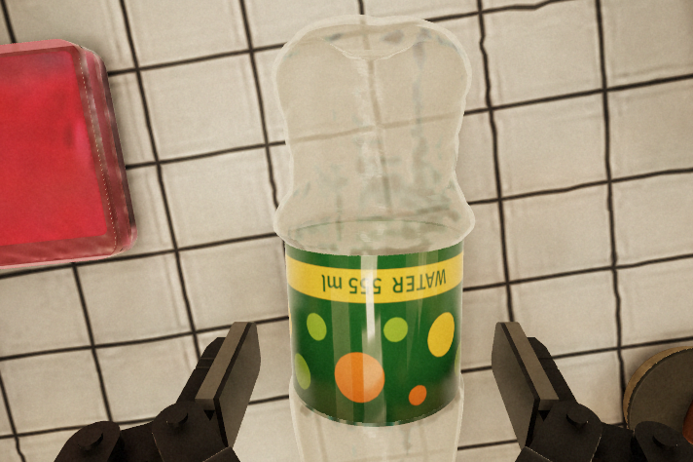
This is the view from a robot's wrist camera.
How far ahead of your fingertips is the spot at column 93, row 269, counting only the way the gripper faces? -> 3.4 centimetres
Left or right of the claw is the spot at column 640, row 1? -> right
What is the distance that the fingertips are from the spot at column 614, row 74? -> 14.3 centimetres
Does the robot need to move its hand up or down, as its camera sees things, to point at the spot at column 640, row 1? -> up
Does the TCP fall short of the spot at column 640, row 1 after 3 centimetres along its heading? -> yes
